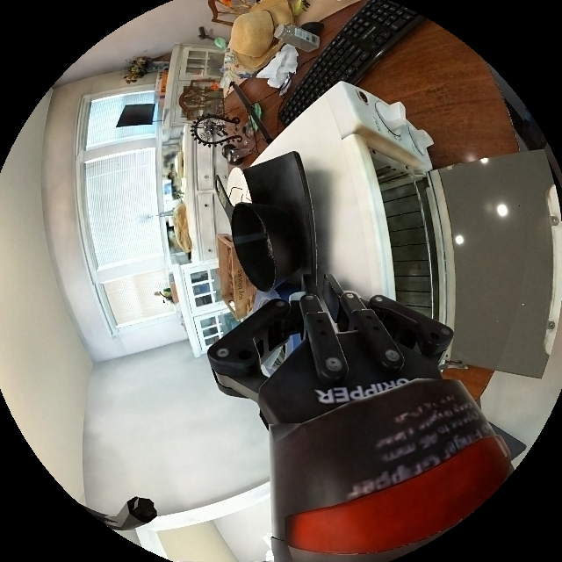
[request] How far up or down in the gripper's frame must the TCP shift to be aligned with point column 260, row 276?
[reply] 1.3 centimeters down
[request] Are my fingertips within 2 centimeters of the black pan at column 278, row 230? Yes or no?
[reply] no
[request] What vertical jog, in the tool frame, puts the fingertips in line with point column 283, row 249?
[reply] 2.8 centimeters up
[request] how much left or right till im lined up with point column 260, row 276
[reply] 5.0 centimeters left
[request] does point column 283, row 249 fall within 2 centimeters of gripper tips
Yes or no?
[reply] no
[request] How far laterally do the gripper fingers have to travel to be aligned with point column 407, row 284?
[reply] 17.3 centimeters right
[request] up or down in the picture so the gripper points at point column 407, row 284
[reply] down
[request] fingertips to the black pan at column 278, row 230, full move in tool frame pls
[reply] 3.1 centimeters left, then 4.2 centimeters up, then 1.3 centimeters forward
